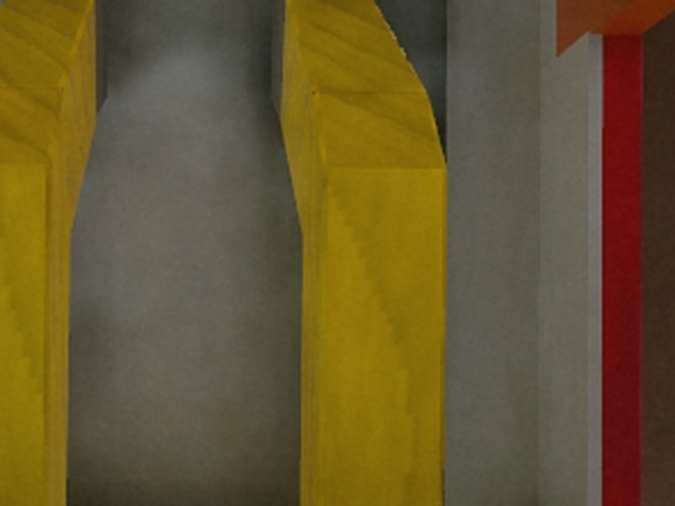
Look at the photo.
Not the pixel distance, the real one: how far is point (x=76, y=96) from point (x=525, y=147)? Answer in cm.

~4.0 cm.

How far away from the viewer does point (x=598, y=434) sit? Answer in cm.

~8.9 cm.

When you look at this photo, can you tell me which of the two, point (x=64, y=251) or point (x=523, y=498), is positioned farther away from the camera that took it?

Point (x=523, y=498).

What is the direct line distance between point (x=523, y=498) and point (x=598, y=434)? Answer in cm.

~1.5 cm.

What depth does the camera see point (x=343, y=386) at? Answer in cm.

~6.9 cm.

